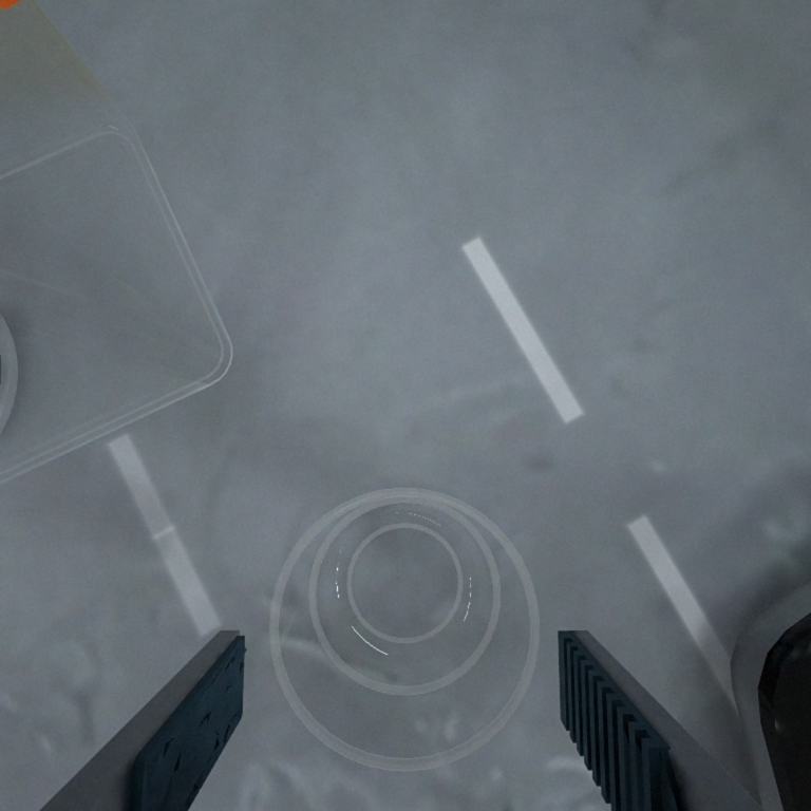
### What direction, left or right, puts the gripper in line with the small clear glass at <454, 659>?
right

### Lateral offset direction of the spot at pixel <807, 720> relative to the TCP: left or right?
right

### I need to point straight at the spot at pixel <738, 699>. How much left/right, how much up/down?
12.5 cm right, 3.1 cm down

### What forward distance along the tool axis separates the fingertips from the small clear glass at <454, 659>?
3.7 cm

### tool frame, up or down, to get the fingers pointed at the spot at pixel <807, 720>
down

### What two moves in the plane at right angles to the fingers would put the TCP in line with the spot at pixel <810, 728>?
12.8 cm right, 2.5 cm down

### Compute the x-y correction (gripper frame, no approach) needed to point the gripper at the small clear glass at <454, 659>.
1.9 cm right, 1.7 cm down

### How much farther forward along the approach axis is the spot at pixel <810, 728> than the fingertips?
1.4 cm

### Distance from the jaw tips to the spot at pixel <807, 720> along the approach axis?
1.4 cm

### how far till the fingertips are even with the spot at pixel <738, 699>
3.6 cm

